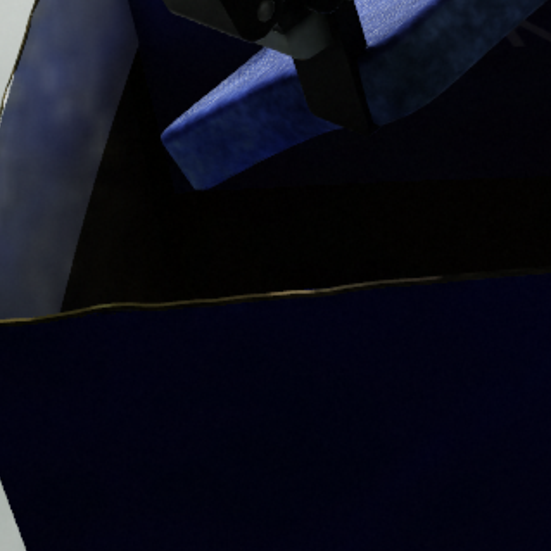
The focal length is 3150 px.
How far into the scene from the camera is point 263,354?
74.2 centimetres

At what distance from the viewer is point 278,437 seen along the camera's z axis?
2.507 feet

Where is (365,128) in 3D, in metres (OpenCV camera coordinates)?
(0.021, -0.034, 0.731)

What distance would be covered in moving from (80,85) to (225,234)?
4.92 inches

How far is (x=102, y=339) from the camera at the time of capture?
0.738 m

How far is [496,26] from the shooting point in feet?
2.400

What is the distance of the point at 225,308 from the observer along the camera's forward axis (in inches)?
28.76

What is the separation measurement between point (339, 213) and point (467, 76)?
0.071 meters

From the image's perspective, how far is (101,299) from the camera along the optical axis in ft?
2.913

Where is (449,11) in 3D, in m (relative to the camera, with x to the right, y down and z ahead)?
(0.040, -0.061, 0.724)

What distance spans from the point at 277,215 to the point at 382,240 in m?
0.033

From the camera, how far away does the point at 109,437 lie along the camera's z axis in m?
0.766

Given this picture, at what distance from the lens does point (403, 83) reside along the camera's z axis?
28.21 inches

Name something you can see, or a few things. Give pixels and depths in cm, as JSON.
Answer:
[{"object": "blue sponge", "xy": [448, 4], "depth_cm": 72.4}]
